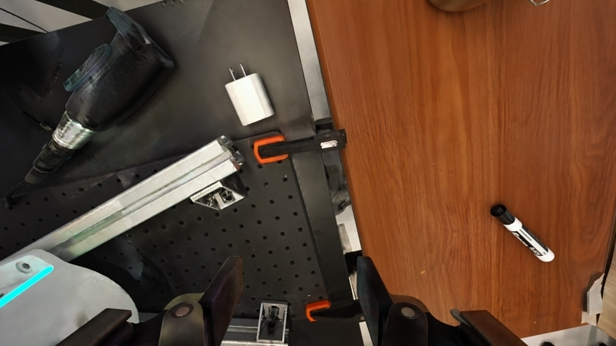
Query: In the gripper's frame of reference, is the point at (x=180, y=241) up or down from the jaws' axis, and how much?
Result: down 7.6 centimeters
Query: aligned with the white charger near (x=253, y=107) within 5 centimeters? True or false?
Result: false
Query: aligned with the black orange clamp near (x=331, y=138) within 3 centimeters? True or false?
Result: false
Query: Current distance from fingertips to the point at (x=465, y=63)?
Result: 27.8 centimeters
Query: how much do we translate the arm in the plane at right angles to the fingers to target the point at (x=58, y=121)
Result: left 29.6 centimeters, up 8.7 centimeters
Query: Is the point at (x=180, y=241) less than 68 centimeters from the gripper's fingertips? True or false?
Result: true
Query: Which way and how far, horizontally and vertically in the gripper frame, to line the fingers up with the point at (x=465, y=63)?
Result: right 17.5 centimeters, up 14.8 centimeters
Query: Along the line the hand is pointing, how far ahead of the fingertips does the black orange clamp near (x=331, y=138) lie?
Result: 14.0 centimeters
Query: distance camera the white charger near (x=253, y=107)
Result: 26.7 centimeters
